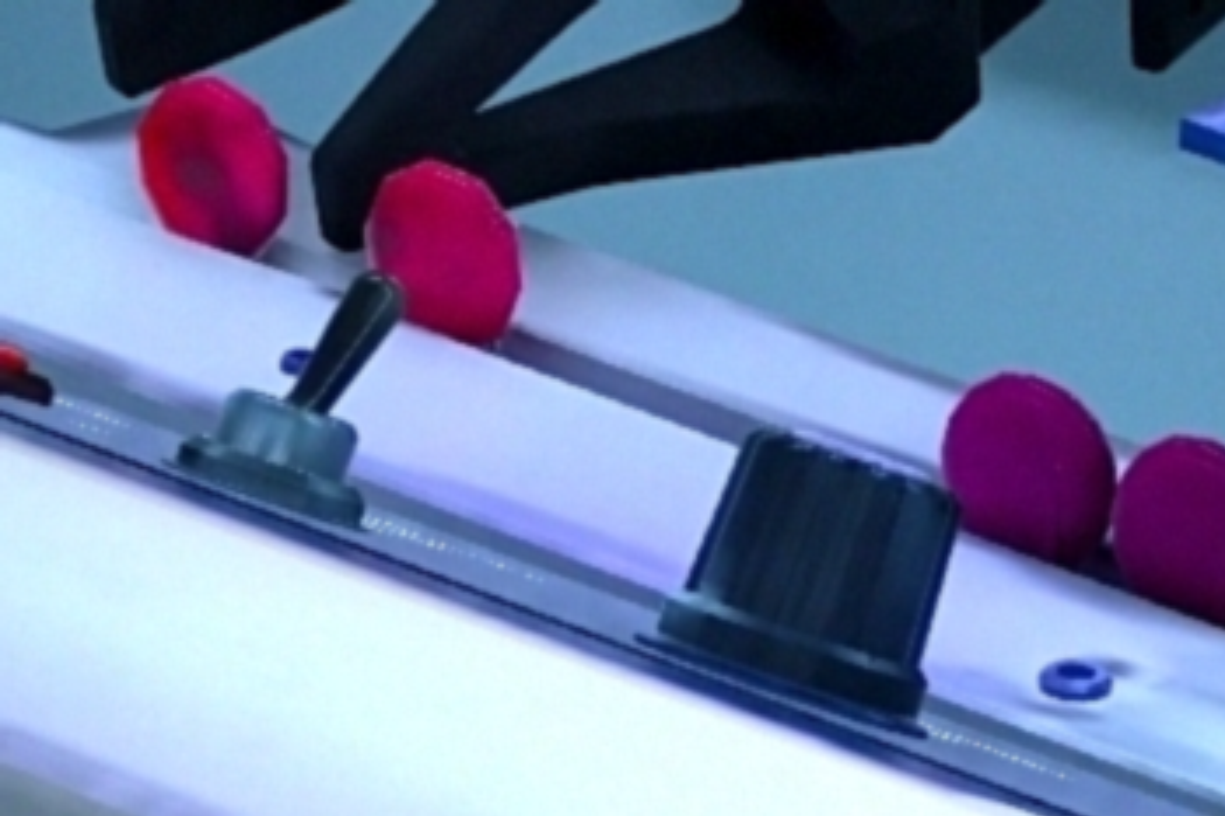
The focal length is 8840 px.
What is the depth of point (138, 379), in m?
0.871
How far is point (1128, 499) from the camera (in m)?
0.838
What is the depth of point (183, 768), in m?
0.677
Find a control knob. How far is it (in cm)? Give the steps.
Position in the image: (838, 541)
Endpoints: (784, 679), (860, 448)
Span in pixels = √((860 − 784)² + (679 − 448)²) = 243 px
True span ≈ 2.1 cm
Distance from the camera = focal length × true span ÷ span in pixels = 8840 × 2.1 ÷ 243 = 76.4 cm
